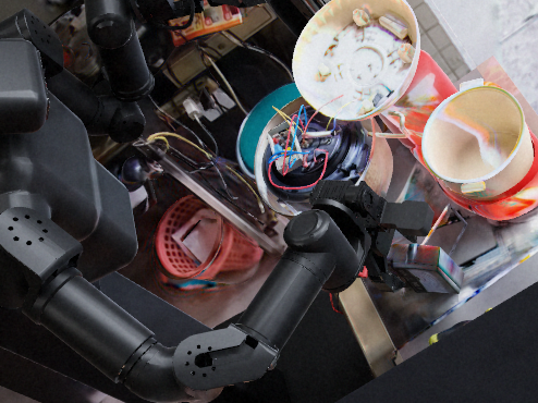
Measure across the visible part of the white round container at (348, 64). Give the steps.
Actual size ≈ 25.7 cm
Edges: (309, 104), (409, 4)
Apparent size = sqrt((409 - 309)^2 + (104 - 4)^2) = 141 px
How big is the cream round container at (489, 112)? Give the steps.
Actual size ≈ 20.1 cm
Edges: (441, 103), (519, 181)
Apparent size = sqrt((519 - 441)^2 + (181 - 103)^2) = 110 px
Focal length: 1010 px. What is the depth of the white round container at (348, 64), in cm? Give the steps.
Distance = focal length * actual size / apparent size = 1010 * 25.7 / 141 = 184.1 cm
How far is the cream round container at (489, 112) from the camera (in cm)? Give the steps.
Distance = focal length * actual size / apparent size = 1010 * 20.1 / 110 = 184.6 cm
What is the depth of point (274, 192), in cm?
185.6
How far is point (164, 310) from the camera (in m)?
2.090
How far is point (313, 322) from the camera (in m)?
2.506
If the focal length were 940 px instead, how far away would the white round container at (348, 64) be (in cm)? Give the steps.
Distance = focal length * actual size / apparent size = 940 * 25.7 / 141 = 171.3 cm
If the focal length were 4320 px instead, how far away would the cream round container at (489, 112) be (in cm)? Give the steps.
Distance = focal length * actual size / apparent size = 4320 * 20.1 / 110 = 789.4 cm
